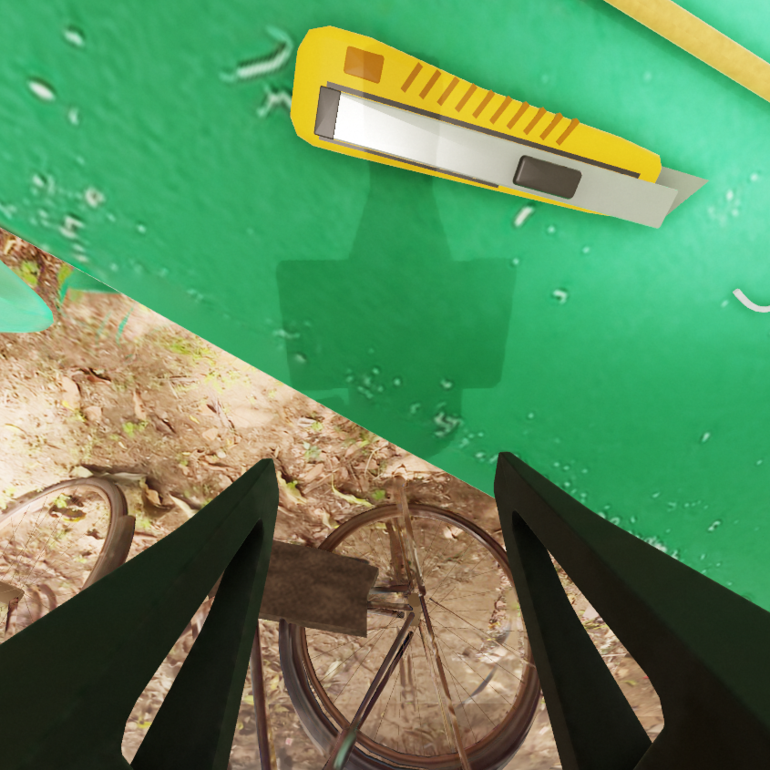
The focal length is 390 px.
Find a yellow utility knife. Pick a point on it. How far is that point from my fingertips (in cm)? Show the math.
Where the fingertips would meet: pixel (387, 474), depth ~ 10.7 cm
Yellow utility knife: pixel (328, 99), depth ~ 12.9 cm
Forward = object depth - fingertip depth = 12.9 - 10.7 = 2.2 cm
Right of the fingertips ~ -2.0 cm
Down from the fingertips ~ -11.6 cm
Total distance = sqrt(forward**2 + right**2 + down**2) = sqrt(2.2**2 + (-2.0)**2 + (-11.6)**2) = 12.0 cm
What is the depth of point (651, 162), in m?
0.15
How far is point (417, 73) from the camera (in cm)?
12.8
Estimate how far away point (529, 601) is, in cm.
8.7
